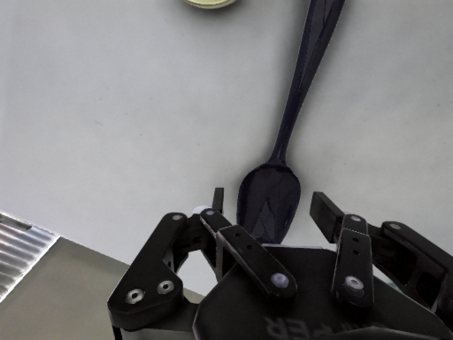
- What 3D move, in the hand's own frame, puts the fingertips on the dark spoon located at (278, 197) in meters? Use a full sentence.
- The hand-frame displacement from the fingertips to the dark spoon located at (278, 197) is 0.014 m to the right, 0.008 m down and 0.013 m forward.
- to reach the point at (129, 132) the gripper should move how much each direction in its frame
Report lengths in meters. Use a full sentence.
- The arm brings its fingertips to the point at (129, 132) by translating the gripper 0.114 m to the left, 0.052 m up and 0.009 m forward.
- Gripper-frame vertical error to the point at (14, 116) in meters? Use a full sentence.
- To line the gripper up with the point at (14, 116) in its own frame, it must move 0.064 m up.
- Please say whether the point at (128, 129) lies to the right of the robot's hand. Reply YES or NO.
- NO
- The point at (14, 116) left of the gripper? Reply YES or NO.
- YES
